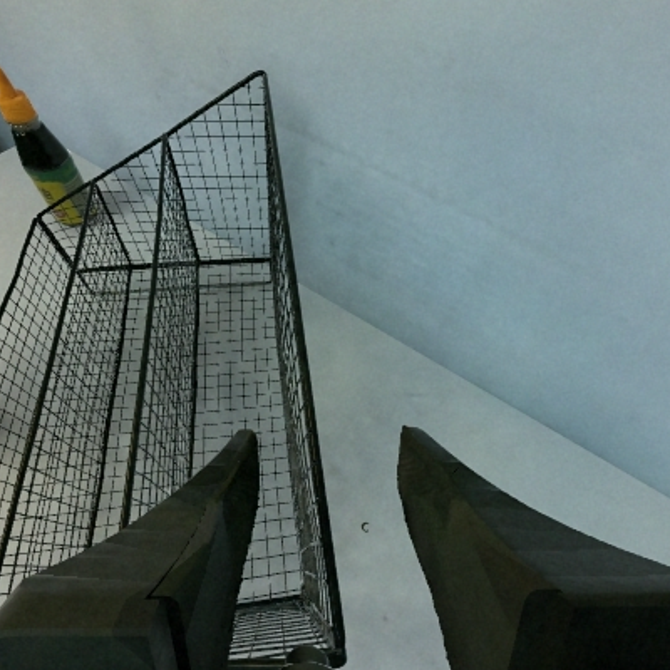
I need to know which of the spot at (x=481, y=181) and the spot at (x=530, y=352) is farther from the camera. Answer in JSON. -> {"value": "spot at (x=530, y=352)"}
I need to know which of the spot at (x=434, y=315) and the spot at (x=41, y=394) is farther from the camera. Answer in JSON. -> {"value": "spot at (x=434, y=315)"}
I need to know which of the spot at (x=489, y=52) and the spot at (x=250, y=288) is farther from the camera. Answer in JSON. -> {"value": "spot at (x=250, y=288)"}
How far into the scene is the sauce bottle at pixel (x=39, y=151), counting from the camera in centimetres? Answer in JSON. -> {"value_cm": 41.9}
What is the distance between the camera and the spot at (x=372, y=389) in centimetres? Answer in JSON. -> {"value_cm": 42.3}
How far apart are the spot at (x=481, y=181) and the sauce bottle at pixel (x=39, y=151) in real space, point to point in centimetres? Answer in JSON. -> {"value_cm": 47.4}
Find the real distance, not the image one, between the spot at (x=530, y=352) and the spot at (x=250, y=288). Answer in centimetres. Answer in JSON. -> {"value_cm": 32.2}
